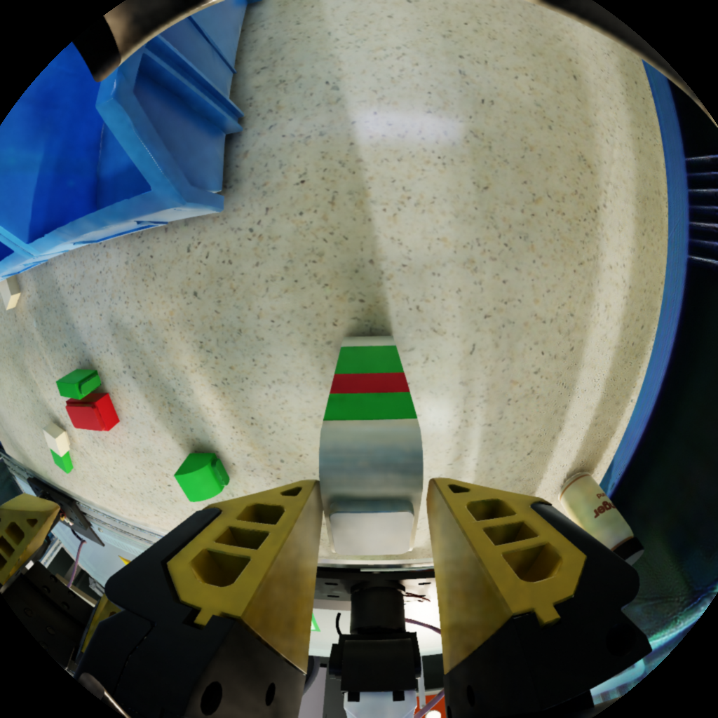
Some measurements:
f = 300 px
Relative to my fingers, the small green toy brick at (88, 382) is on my left.
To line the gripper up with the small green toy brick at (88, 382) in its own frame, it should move 25.1 cm to the left and 1.2 cm down.
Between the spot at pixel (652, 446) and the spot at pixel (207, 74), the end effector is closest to the spot at pixel (207, 74).
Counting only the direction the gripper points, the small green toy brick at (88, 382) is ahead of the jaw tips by 8.7 cm.
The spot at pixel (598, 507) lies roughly 25.1 cm from the fingertips.
